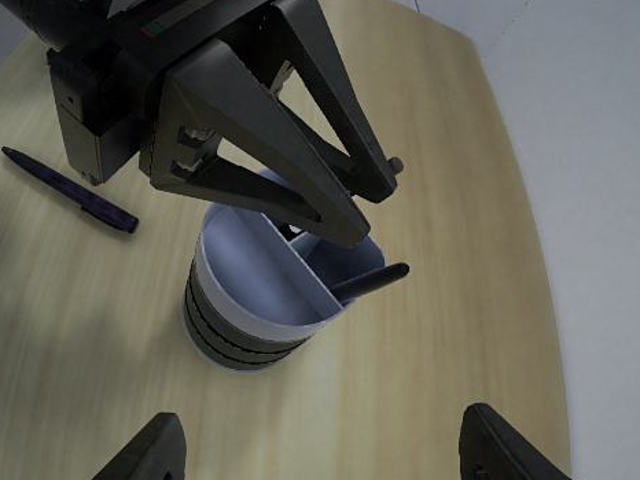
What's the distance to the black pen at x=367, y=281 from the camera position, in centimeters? 16.5
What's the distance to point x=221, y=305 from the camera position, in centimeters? 18.1
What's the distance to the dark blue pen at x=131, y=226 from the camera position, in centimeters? 26.2
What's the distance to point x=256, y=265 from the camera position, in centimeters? 20.5
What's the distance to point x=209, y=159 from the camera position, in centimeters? 14.9
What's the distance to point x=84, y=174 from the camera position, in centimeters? 13.3
